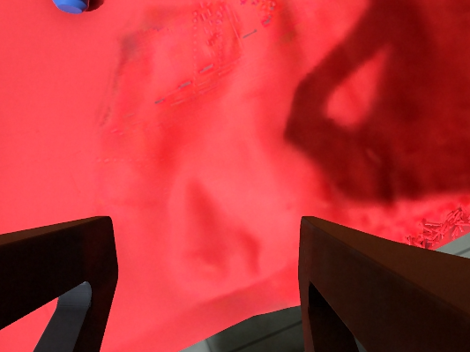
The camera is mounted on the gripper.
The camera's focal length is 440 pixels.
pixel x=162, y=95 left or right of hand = Left.
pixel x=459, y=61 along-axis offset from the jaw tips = 83 mm.
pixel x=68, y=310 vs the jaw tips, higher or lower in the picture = Lower.
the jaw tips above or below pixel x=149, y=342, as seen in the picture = Above.
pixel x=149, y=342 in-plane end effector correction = Left 26 mm and down 63 mm.
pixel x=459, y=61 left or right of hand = Right.
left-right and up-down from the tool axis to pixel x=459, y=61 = Right 84 mm and up 26 mm.
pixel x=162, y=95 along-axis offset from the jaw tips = 79 mm.
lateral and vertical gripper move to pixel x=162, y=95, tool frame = Left 23 mm and up 15 mm.
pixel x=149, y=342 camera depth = 152 mm.
